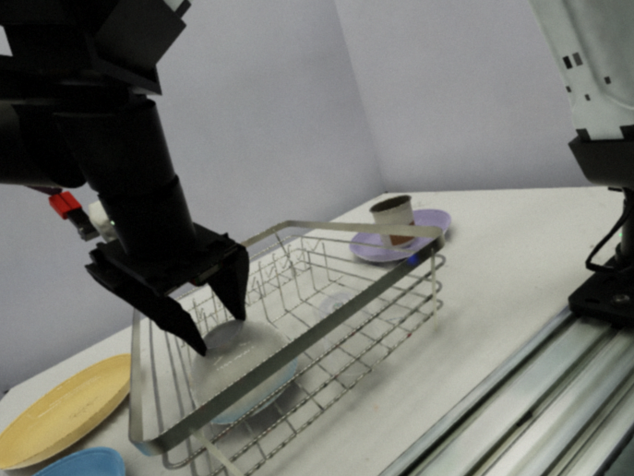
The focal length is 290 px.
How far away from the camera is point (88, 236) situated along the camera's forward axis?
0.979ft

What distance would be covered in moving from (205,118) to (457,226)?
650 millimetres

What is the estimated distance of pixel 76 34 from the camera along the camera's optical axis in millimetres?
172

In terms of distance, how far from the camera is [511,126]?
626 mm

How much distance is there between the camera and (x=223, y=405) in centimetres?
17.8

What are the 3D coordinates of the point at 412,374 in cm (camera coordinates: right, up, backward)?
(9.6, -13.9, -26.7)

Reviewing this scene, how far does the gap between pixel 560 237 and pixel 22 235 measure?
993mm

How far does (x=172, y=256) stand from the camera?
24.7 centimetres

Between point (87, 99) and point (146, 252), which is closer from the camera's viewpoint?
point (87, 99)

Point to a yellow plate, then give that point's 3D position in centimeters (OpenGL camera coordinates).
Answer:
(82, 398), at (-37.9, -26.9, -46.2)

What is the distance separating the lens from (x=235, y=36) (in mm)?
817

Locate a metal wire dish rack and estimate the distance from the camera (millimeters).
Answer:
(329,322), 215 millimeters

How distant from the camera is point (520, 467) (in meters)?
0.159

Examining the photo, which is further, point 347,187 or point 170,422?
point 347,187

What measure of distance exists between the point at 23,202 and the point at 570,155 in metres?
1.084

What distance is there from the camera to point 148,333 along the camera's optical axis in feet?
2.072

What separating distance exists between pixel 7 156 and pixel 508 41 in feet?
2.410

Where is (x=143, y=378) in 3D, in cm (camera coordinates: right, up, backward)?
(-27.8, -23.5, -45.8)

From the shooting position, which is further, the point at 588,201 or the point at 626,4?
the point at 588,201
